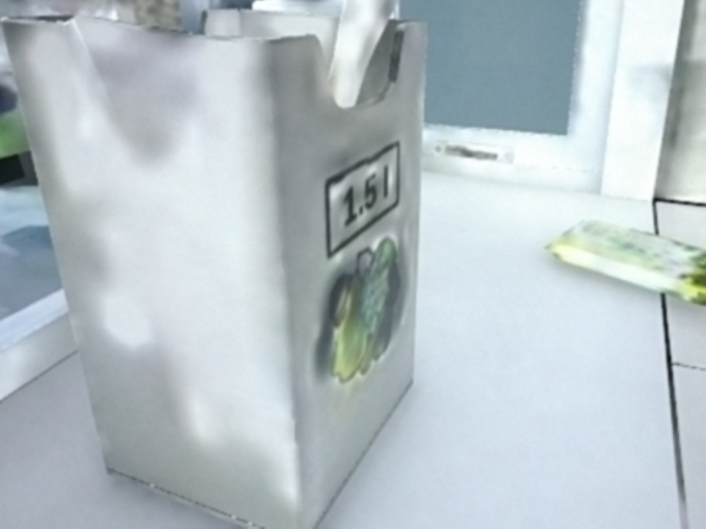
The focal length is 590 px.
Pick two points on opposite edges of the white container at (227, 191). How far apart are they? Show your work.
Physical size ≈ 20.0 cm
Opposite edges: (195, 508), (214, 9)
Apparent size = √((214 − 195)² + (508 − 9)²) = 499 px
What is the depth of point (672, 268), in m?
0.40
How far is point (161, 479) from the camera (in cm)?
22.7
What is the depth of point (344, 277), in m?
0.21
